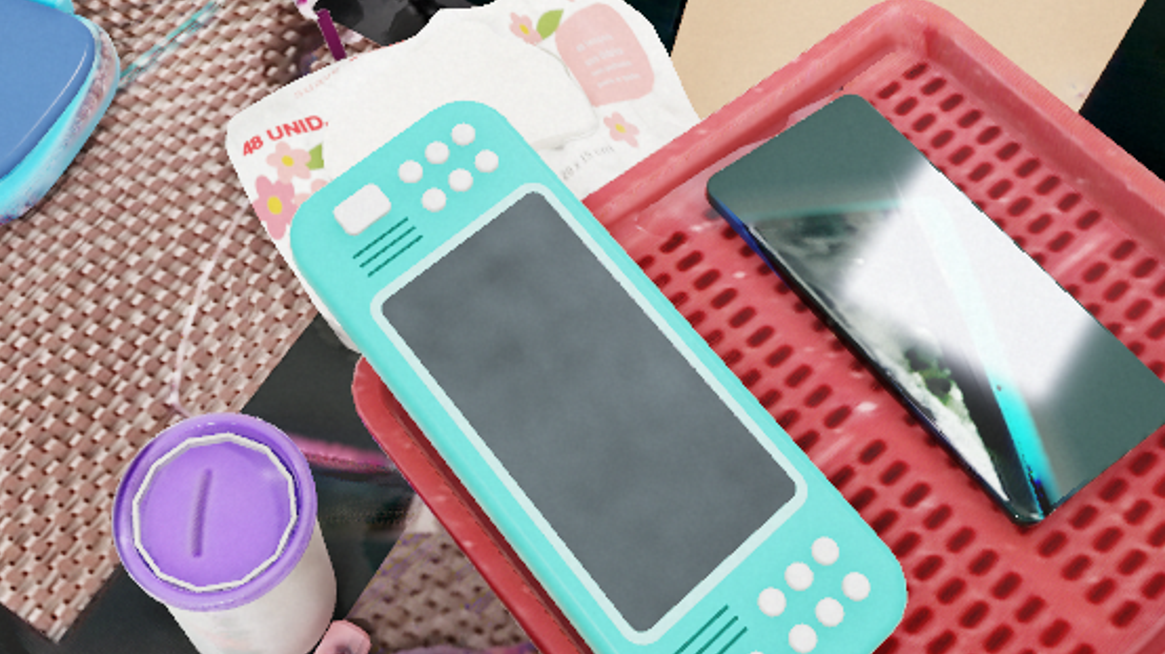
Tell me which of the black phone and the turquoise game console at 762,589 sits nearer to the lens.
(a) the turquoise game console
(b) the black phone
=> (a) the turquoise game console
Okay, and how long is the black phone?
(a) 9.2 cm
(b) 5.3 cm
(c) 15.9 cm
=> (c) 15.9 cm
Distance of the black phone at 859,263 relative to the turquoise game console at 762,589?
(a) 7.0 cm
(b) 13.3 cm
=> (b) 13.3 cm
